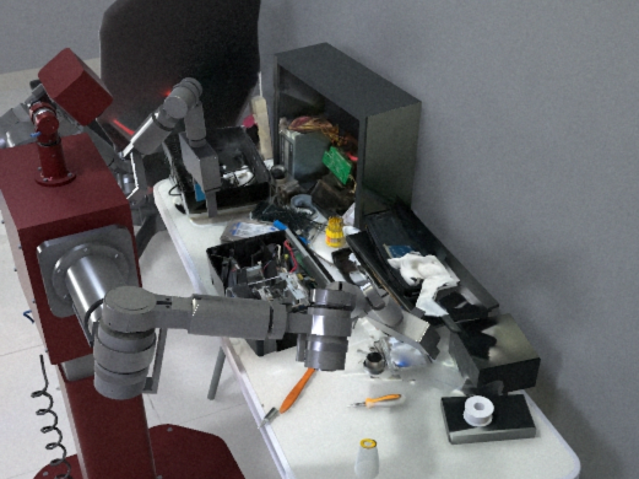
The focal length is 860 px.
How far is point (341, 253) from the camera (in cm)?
216.3
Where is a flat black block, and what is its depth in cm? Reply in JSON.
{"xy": [519, 418], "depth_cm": 173.5}
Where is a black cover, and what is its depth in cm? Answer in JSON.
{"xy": [415, 235], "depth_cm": 207.2}
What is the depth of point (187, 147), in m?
2.009
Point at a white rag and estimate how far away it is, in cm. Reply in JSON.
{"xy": [420, 265], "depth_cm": 195.1}
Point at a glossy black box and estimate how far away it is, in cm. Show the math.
Position in the image: (497, 353)
Opposite edges: (456, 365), (531, 345)
Span in pixels = sqrt((531 - 456)**2 + (365 - 345)**2) = 78 px
True span ~ 16.8 cm
Depth = focal length * true span / span in pixels = 860 * 16.8 / 78 = 185.2 cm
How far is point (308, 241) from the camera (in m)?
2.177
